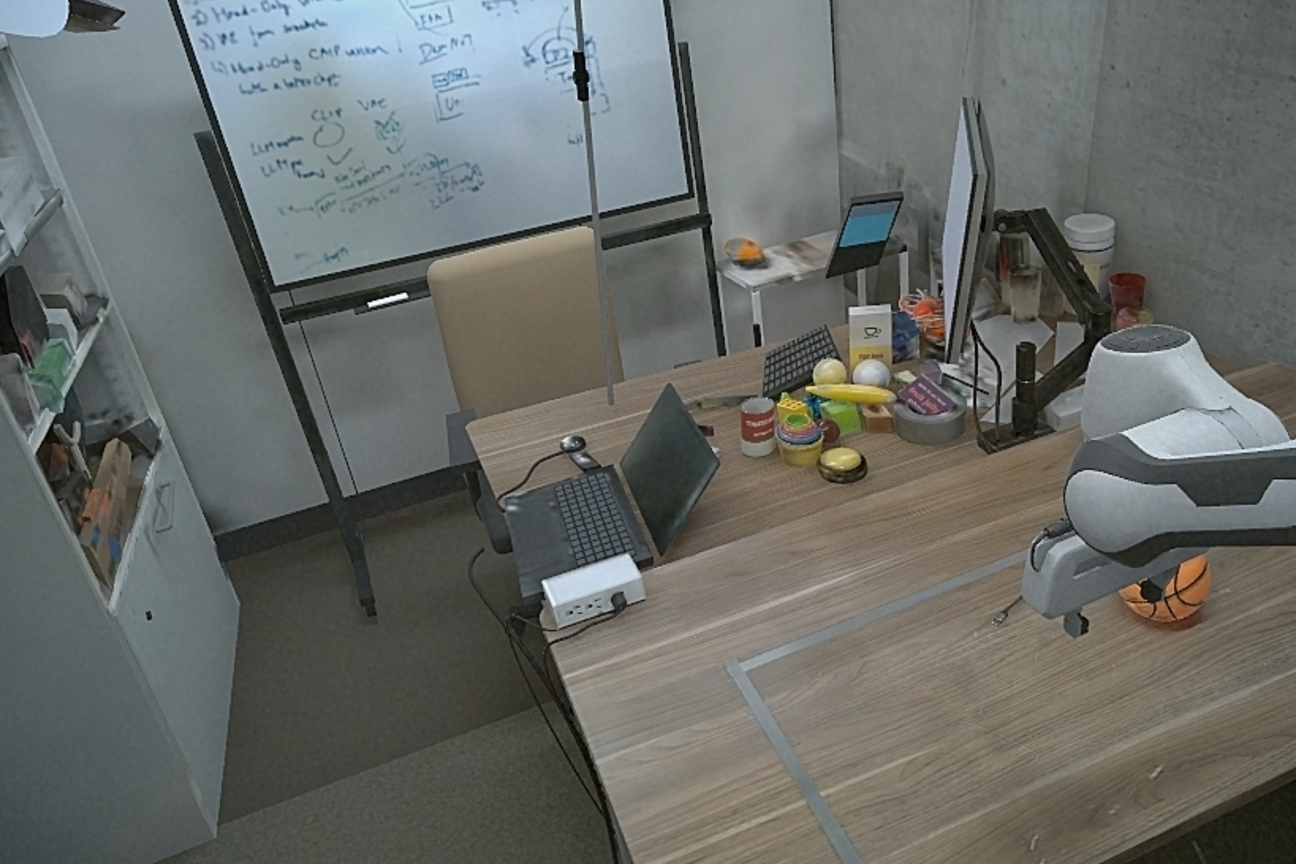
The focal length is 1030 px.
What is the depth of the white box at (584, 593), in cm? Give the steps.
True size: about 14.1 cm
Opposite edges: (549, 606), (640, 575)
Size in the image = sqrt((640 - 549)^2 + (606 - 575)^2) = 96 px
Depth = focal length * true size / size in the image = 1030 * 14.1 / 96 = 151.3 cm
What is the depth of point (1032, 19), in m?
2.424
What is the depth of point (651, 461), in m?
1.877
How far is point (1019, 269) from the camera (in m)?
2.357
